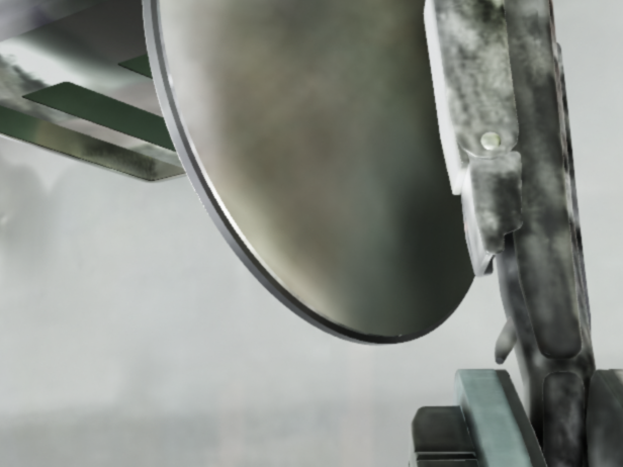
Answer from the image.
Input: Give the depth of the surface at x=66, y=407 relative to the camera. In mm, please.
Output: 775 mm
Input: Would the surface at x=197, y=249 be more than 2000 mm from the camera in this shot?
Output: no
Input: Tell me how far into the scene the surface at x=124, y=460 sits, measured from the camera. In mm, please.
Output: 732 mm
